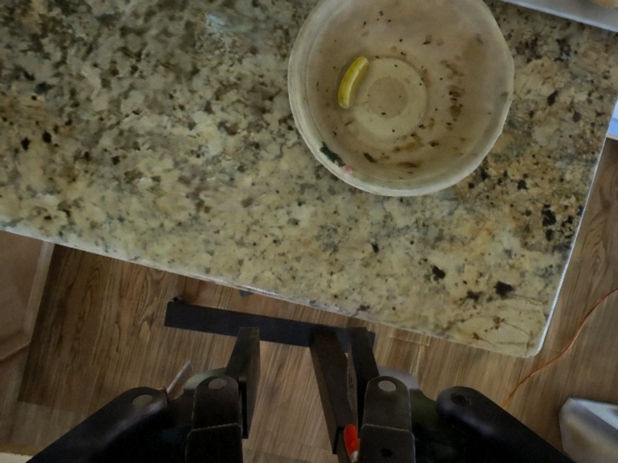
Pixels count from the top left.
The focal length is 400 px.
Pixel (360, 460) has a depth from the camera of 8.3cm.
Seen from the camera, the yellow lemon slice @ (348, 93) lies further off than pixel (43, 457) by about 31.3cm.
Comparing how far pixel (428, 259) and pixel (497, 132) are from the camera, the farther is pixel (428, 259).
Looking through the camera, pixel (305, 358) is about 138.1cm away.
